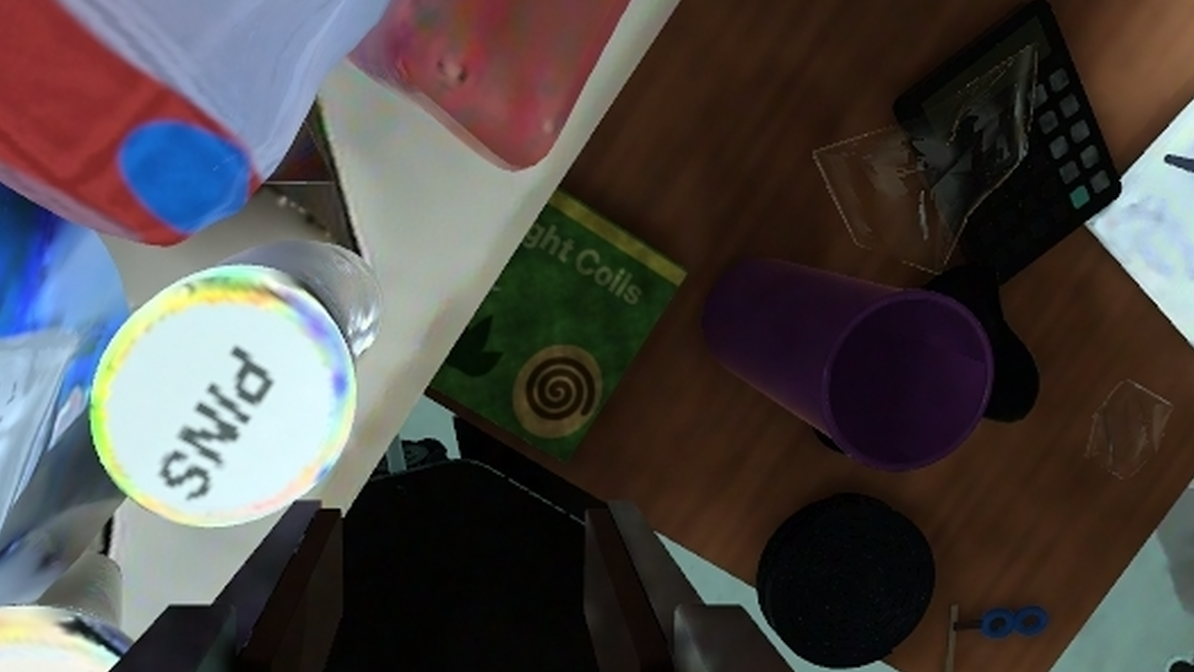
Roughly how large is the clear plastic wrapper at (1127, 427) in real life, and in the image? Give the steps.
Actual size: about 6.1 cm
Edge pixels: (1104, 467), (1150, 390)
Size in the image = sqrt((1150 - 1104)^2 + (467 - 390)^2) = 90 px
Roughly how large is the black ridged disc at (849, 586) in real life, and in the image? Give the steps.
Actual size: about 11.9 cm
Edge pixels: (789, 647), (914, 522)
Size in the image = sqrt((914 - 789)^2 + (647 - 522)^2) = 177 px
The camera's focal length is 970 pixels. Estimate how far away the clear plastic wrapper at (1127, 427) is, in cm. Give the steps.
Distance from the camera = focal length * actual size / size in the image = 970 * 6.1 / 90 = 65.7 cm
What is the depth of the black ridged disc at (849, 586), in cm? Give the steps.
Distance from the camera = focal length * actual size / size in the image = 970 * 11.9 / 177 = 65.2 cm
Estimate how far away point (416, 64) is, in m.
0.248
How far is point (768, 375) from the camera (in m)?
0.529
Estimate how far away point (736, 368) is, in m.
0.586
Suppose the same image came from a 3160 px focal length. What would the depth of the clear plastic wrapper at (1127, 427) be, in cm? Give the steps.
Distance from the camera = focal length * actual size / size in the image = 3160 * 6.1 / 90 = 214.2 cm
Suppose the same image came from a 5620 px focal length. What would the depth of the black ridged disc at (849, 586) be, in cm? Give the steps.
Distance from the camera = focal length * actual size / size in the image = 5620 * 11.9 / 177 = 377.8 cm
